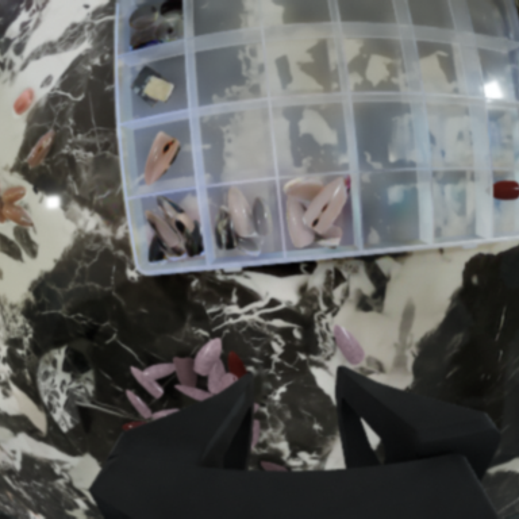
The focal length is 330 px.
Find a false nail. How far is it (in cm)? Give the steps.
Position in the image: (243, 211)
Edge pixels: (232, 186), (248, 235)
Apparent span = √((248 - 232)² + (235 - 186)²) = 52 px
Physical span ≈ 2.3 cm
Depth = focal length · physical span / apparent span = 330 · 2.3 / 52 = 14.6 cm
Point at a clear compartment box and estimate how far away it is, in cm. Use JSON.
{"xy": [427, 156], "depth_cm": 13.0}
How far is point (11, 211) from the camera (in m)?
0.145
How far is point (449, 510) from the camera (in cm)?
3.8
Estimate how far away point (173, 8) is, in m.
0.122
